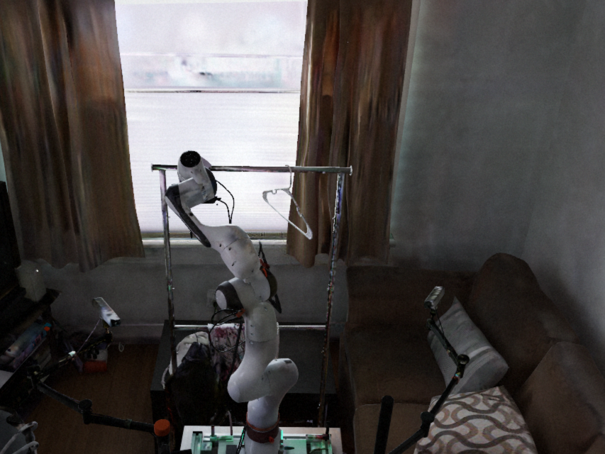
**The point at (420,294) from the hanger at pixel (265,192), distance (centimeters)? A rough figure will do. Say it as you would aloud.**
one hundred twenty-four centimetres

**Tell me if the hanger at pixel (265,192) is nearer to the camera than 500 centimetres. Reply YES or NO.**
YES

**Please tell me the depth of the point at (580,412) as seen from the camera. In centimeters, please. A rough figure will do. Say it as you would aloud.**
two hundred fifty-seven centimetres

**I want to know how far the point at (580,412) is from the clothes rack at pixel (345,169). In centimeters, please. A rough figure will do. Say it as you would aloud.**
one hundred thirty-three centimetres

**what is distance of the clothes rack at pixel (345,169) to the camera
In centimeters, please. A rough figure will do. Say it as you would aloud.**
two hundred fifty-one centimetres

